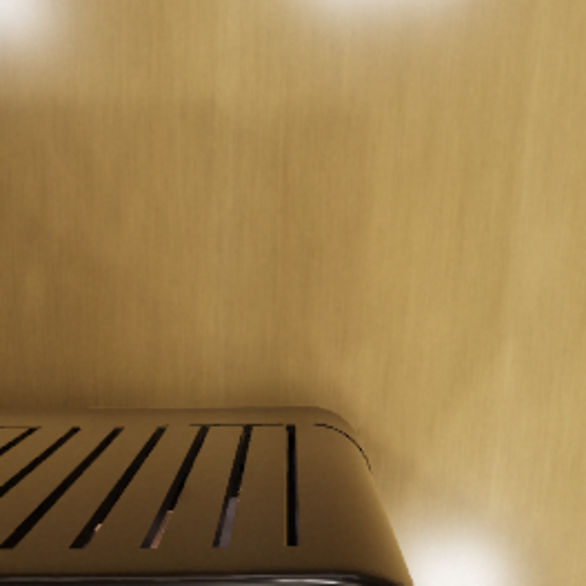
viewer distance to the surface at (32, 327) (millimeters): 202
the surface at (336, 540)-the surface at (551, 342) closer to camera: surface at (336, 540)
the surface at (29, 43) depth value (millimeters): 195
